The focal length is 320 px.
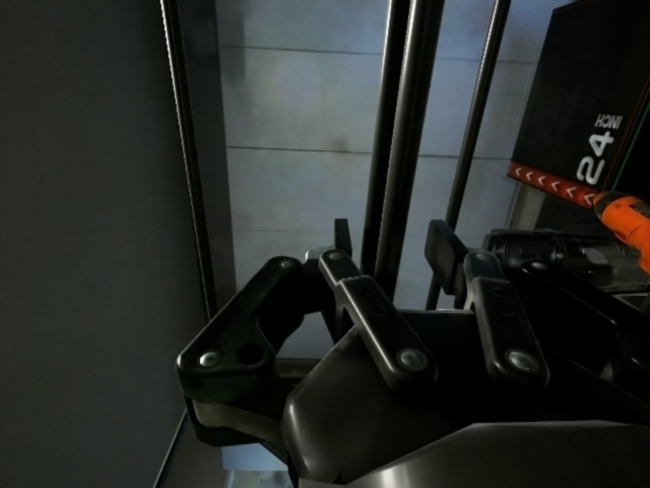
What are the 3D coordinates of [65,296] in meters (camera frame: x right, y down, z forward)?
(-1.247, 0.251, 1.551)

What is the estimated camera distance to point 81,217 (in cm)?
164.0

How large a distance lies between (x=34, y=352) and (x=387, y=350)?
187.2 cm

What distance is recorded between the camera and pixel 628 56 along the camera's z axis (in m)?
1.090

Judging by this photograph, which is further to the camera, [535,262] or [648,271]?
[648,271]

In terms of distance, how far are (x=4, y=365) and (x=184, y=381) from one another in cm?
174.6

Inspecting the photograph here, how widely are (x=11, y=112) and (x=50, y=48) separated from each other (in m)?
0.386

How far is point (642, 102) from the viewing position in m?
1.039

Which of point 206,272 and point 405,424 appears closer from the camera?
point 405,424

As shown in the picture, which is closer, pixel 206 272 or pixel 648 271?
pixel 206 272

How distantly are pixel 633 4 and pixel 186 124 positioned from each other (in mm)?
1585

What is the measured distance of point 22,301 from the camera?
132.3 centimetres

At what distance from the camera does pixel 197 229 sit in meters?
0.254

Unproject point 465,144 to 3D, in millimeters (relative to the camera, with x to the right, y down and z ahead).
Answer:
(99, -70, 228)

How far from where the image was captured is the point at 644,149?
1.098 m

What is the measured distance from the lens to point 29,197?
1.339 m

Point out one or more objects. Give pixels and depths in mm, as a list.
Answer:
- black rack (391, 158): 110 mm

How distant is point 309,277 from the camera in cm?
12.1
